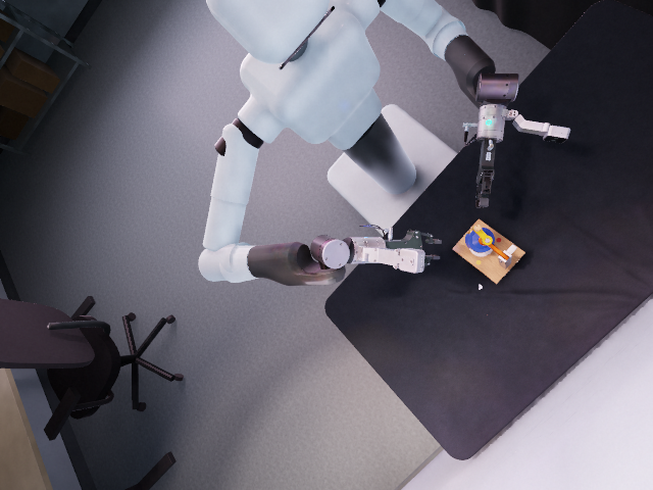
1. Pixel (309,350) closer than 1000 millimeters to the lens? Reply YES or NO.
NO
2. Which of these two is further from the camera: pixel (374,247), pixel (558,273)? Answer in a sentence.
The more distant is pixel (558,273).
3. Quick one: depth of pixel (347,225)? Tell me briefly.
Close to 2095 millimeters.
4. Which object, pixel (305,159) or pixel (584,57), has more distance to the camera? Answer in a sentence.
I think pixel (305,159).
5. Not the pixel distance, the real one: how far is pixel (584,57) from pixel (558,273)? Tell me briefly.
Roughly 598 millimeters.
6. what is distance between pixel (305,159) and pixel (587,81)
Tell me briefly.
About 1482 millimeters, straight-line.
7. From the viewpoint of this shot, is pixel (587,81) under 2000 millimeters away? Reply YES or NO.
YES
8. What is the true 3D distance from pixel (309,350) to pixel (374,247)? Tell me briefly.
Roughly 1428 millimeters in a straight line.
